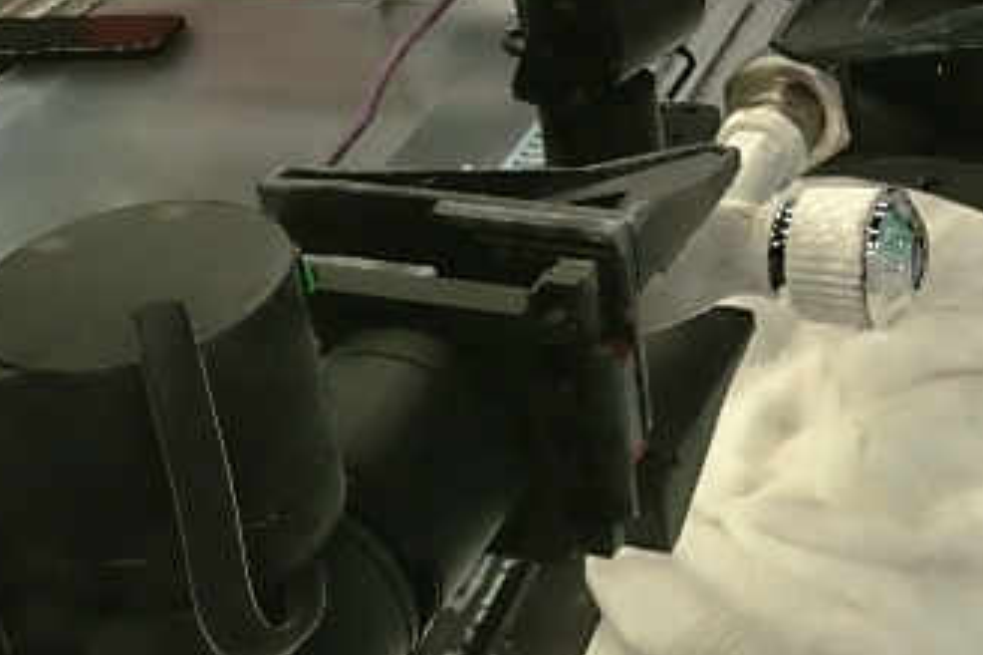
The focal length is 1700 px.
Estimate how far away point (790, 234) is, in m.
0.45
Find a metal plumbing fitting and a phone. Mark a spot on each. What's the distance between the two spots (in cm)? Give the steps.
Metal plumbing fitting: at (814, 109), depth ≈ 52.7 cm
Phone: at (73, 34), depth ≈ 115.7 cm
Difference across the image ≈ 47.5 cm
Depth difference = 115.7 − 52.7 = 63.0 cm
Straight-line distance = √(difference across the image² + depth difference²) = √(47.5² + 63.0²) = 78.9 cm
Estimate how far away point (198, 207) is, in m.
0.32
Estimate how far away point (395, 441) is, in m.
0.36
